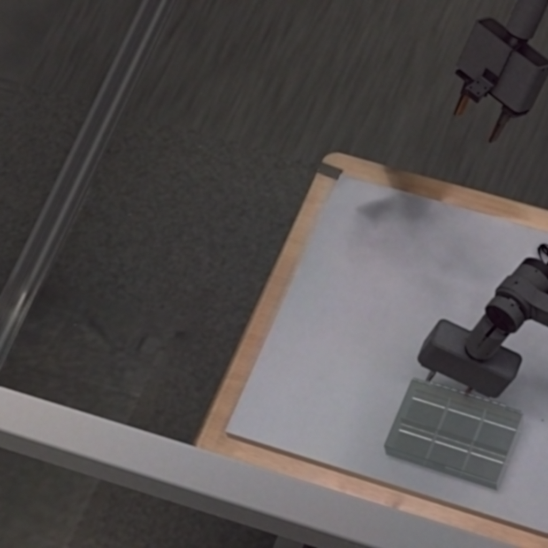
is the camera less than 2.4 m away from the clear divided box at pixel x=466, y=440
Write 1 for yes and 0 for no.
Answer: 0
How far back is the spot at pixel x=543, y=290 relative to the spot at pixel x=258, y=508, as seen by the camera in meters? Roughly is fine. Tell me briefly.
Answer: Roughly 1.3 m farther from the camera.
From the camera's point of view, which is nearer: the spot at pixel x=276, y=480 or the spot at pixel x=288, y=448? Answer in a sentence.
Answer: It looks like the spot at pixel x=276, y=480 is nearer.
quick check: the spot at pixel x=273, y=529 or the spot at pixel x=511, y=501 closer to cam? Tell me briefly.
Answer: Should be the spot at pixel x=273, y=529.
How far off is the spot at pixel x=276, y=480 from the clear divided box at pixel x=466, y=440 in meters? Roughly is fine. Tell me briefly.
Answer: Somewhere around 1.5 m.
